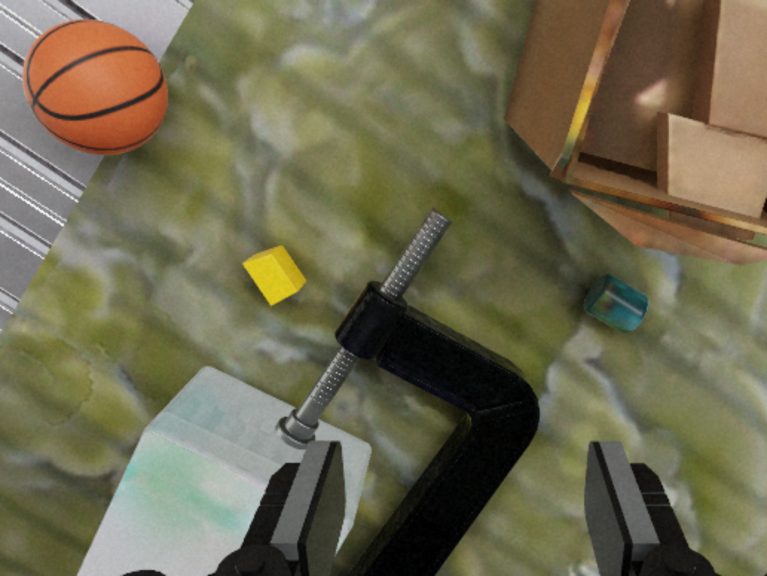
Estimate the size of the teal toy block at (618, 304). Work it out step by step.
True span ≈ 3.4 cm
Edges: (590, 288), (642, 318)
Span in the image = √((642 - 590)² + (318 - 288)²) = 60 px
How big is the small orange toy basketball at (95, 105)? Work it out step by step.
True span ≈ 6.0 cm
Edges: (95, 19), (95, 154)
Span in the image = 154 - 19 = 135 px
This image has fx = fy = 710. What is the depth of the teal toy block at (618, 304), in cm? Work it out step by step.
Distance = focal length × true span / span in the image = 710 × 3.4 / 60 = 40.2 cm
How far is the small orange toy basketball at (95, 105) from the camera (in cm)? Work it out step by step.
Distance = focal length × true span / span in the image = 710 × 6.0 / 135 = 31.6 cm
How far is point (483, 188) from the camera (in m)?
0.39
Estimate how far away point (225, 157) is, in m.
0.38
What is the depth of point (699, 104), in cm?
26.7
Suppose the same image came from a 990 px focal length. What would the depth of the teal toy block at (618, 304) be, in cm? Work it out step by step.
Distance = focal length × true span / span in the image = 990 × 3.4 / 60 = 56.1 cm
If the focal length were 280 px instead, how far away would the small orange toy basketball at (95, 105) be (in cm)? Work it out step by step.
Distance = focal length × true span / span in the image = 280 × 6.0 / 135 = 12.4 cm
